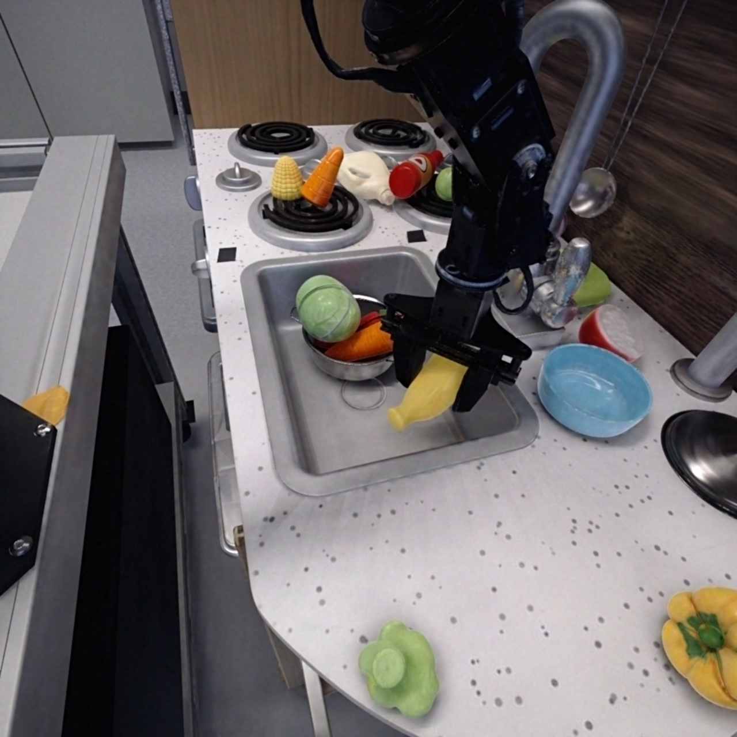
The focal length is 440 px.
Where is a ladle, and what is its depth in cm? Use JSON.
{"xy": [593, 190], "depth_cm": 42.7}
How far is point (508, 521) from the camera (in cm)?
26.8
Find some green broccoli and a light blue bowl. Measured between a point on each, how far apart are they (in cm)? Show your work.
Green broccoli: pixel (399, 677), depth ≈ 17.4 cm
Light blue bowl: pixel (588, 392), depth ≈ 34.3 cm
Offset across the image ≈ 19.0 cm
Depth offset = 34.3 - 17.4 = 16.9 cm
Distance = √(offset across the image² + depth offset²) = √(19.0² + 16.9²) = 25.4 cm
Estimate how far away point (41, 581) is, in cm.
19.5
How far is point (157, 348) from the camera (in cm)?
71.2
